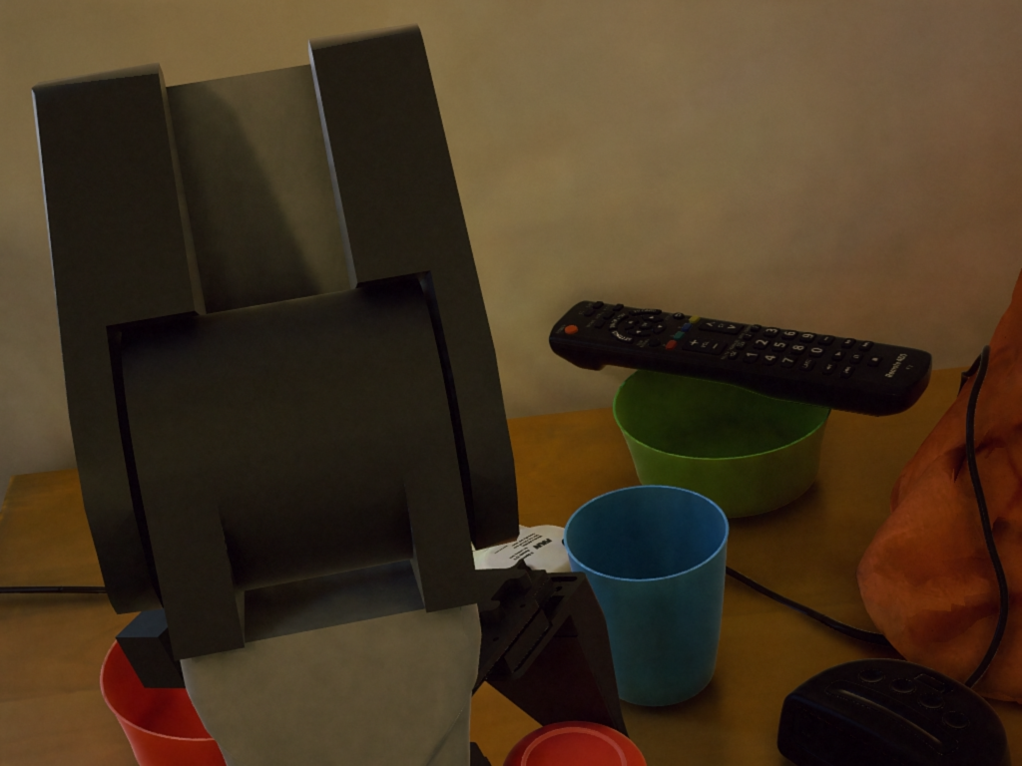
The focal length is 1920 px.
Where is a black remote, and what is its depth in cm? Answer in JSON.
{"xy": [797, 367], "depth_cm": 102.2}
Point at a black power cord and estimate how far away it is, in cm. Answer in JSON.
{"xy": [1003, 589], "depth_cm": 90.0}
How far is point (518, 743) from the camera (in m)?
0.737
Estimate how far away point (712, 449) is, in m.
1.093
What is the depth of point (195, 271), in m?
0.441
